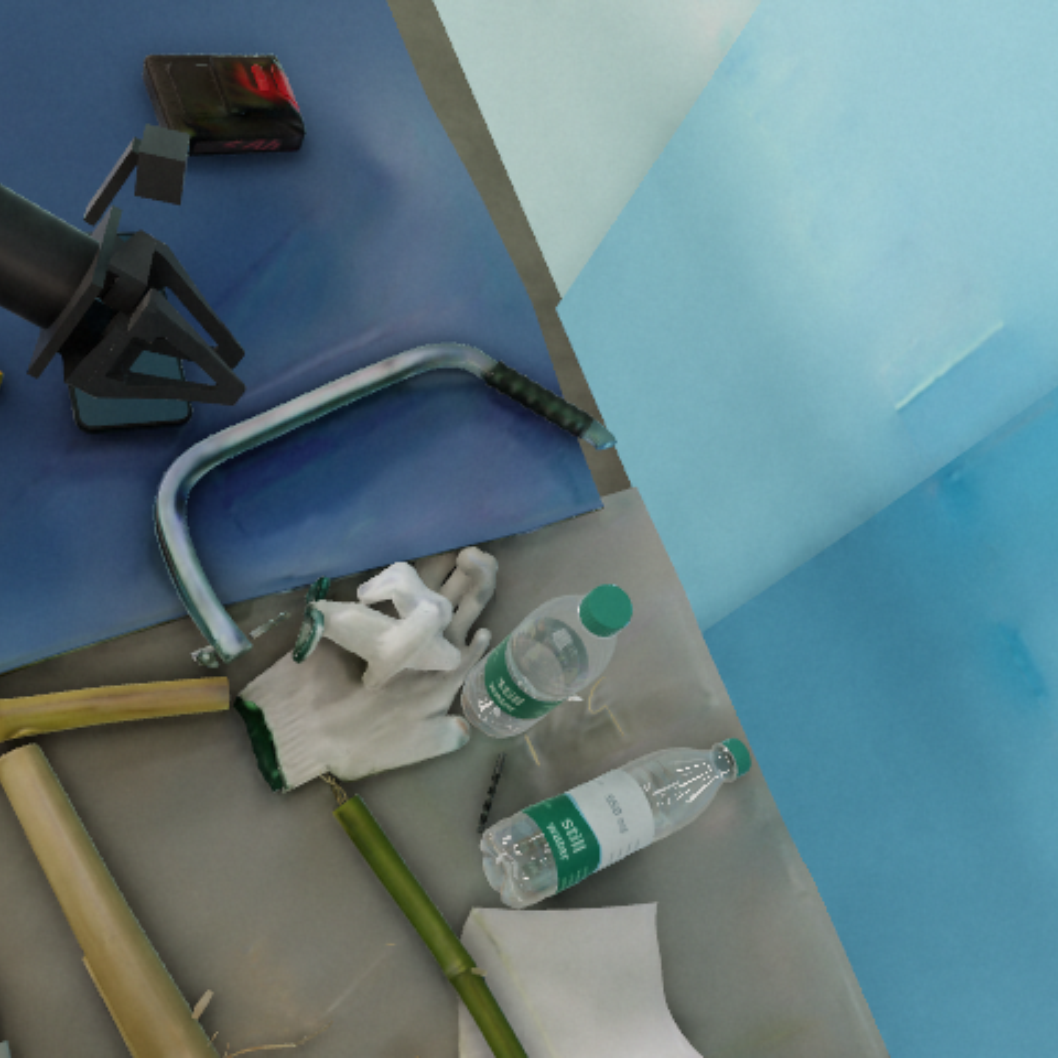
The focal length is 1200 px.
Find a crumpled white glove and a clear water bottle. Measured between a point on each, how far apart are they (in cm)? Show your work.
Crumpled white glove: at (355, 631), depth ≈ 84.5 cm
Clear water bottle: at (629, 799), depth ≈ 87.2 cm
Offset in the image plane ≈ 22.8 cm
Depth offset = 87.2 - 84.5 = 2.7 cm
Straight-line distance = √(offset in the image plane² + depth offset²) = √(22.8² + 2.7²) = 23.0 cm
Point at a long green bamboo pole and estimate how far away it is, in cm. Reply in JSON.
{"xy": [488, 1015], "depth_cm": 80.6}
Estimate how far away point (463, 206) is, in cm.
107.3
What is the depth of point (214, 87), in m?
0.959
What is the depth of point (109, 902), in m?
0.722
